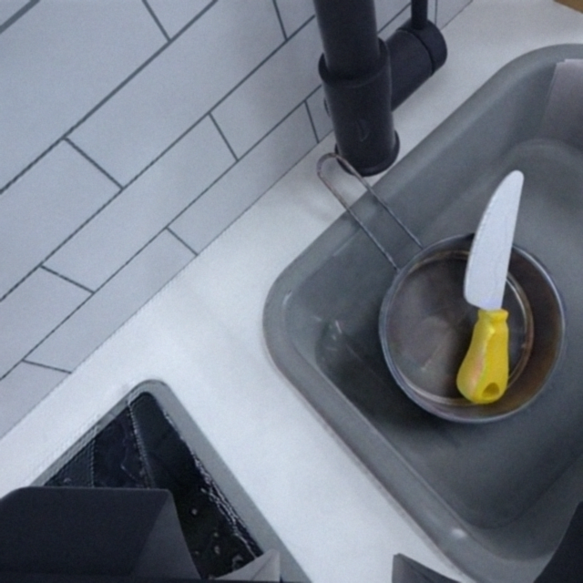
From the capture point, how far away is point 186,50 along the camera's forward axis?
0.177 meters

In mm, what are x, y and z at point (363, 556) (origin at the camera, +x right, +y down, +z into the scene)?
(31, 113, 194)

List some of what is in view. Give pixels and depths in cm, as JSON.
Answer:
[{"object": "knife", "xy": [481, 270], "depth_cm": 23.5}, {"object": "tap spout", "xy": [337, 30], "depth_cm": 17.6}, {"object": "tap lever", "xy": [414, 24], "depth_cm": 21.4}]

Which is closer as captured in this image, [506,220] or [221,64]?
[221,64]

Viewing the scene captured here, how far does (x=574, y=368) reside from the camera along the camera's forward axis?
25.6 centimetres

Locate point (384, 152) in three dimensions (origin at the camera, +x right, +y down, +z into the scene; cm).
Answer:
(5.0, -7.5, 24.5)

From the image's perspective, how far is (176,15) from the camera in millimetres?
165

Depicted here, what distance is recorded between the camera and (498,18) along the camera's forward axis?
0.271 metres

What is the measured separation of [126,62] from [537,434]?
268 mm

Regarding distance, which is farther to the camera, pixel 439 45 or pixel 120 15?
pixel 439 45

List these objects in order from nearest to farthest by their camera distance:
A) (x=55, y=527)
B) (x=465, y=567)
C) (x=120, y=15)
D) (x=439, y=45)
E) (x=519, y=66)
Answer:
(x=55, y=527) < (x=120, y=15) < (x=465, y=567) < (x=439, y=45) < (x=519, y=66)

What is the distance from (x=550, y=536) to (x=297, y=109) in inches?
9.05

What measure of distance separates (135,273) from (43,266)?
50mm

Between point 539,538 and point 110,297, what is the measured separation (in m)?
0.232

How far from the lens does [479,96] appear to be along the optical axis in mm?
250

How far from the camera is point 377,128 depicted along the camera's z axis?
0.738 ft

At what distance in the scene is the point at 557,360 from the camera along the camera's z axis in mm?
236

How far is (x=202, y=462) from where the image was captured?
221 millimetres
